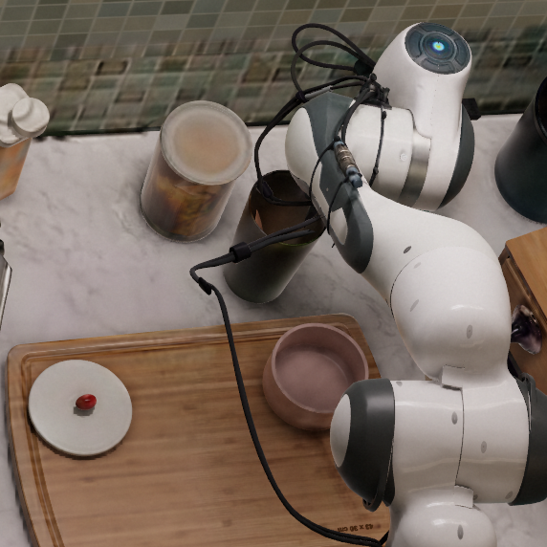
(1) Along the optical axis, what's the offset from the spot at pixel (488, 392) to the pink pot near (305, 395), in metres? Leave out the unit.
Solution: 0.68
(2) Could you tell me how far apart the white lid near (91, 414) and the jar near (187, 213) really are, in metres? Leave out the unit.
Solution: 0.26
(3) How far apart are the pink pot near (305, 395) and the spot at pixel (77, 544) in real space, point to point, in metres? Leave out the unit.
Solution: 0.32
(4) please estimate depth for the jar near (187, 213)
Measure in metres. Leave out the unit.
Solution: 4.23
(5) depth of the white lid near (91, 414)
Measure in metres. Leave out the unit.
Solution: 4.12
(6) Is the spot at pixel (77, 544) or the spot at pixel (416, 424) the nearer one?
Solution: spot at pixel (416, 424)
